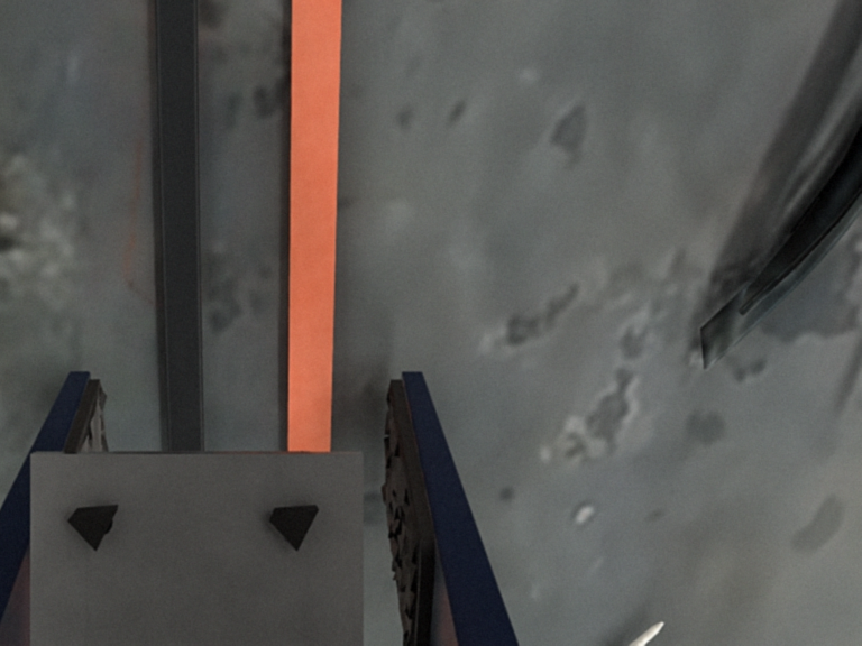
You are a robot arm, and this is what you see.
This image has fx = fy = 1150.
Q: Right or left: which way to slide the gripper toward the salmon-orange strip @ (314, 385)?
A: Right
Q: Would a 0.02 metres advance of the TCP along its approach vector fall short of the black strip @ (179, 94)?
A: No
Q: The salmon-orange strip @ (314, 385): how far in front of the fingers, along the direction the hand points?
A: 0.7 centimetres
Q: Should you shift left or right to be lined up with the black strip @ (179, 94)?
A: Left
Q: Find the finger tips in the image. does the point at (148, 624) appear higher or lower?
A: Lower
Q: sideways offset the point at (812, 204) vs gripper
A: Right by 9.9 centimetres
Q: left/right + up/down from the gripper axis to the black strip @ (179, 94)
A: Left by 1.1 centimetres, then up by 6.1 centimetres
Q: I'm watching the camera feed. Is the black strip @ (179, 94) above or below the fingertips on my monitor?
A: Above
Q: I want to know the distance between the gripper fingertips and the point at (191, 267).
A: 3.3 centimetres
